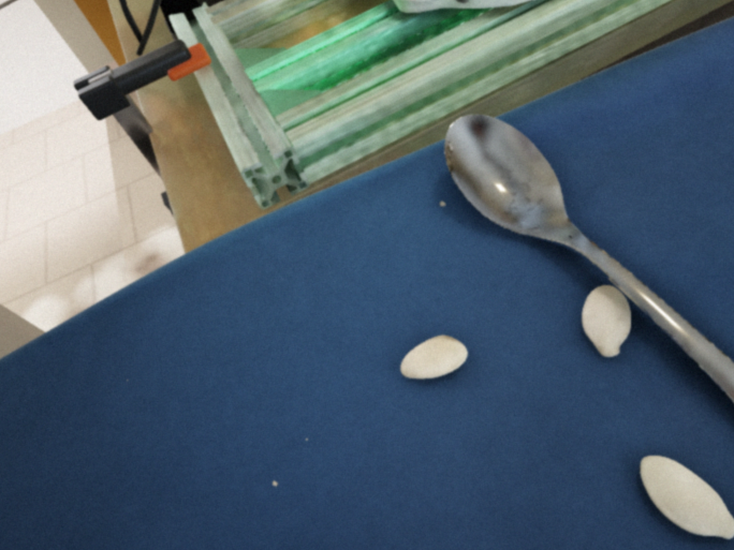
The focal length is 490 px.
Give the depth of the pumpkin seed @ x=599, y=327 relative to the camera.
0.135 meters
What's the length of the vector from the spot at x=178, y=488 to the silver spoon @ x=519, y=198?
0.145 meters
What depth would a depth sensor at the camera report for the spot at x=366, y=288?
0.167 meters
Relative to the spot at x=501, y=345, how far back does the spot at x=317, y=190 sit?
0.202 meters
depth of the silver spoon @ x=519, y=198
0.175 meters
